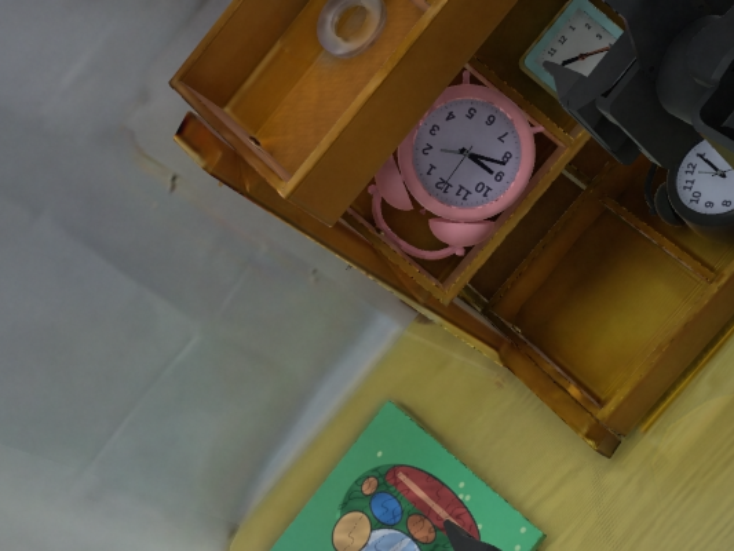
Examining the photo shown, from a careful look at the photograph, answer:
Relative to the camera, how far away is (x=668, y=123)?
67.6 centimetres

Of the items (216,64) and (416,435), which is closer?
(216,64)

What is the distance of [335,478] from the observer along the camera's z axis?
42.16 inches

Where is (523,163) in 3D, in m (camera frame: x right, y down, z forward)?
(0.104, -0.074, 0.826)

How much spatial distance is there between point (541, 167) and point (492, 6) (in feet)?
0.627

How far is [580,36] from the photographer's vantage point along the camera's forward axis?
836 mm

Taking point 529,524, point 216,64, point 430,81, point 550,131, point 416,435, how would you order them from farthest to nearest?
point 416,435
point 529,524
point 550,131
point 216,64
point 430,81

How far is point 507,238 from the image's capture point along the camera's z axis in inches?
42.25

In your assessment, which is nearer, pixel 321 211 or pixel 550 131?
pixel 321 211

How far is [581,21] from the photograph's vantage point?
83.5 centimetres

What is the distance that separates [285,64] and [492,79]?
0.461 ft

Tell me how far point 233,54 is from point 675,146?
27.3cm

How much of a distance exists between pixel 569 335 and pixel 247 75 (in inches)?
14.68

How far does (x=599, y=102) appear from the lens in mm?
661

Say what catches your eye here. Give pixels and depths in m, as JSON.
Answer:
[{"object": "tape roll", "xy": [357, 44], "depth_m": 0.743}, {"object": "pink round alarm clock", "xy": [484, 143], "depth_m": 0.830}]

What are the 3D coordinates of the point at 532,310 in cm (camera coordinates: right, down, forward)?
(13.7, 2.9, 103.6)

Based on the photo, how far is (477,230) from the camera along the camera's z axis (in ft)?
2.737

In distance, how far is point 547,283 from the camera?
1.037m
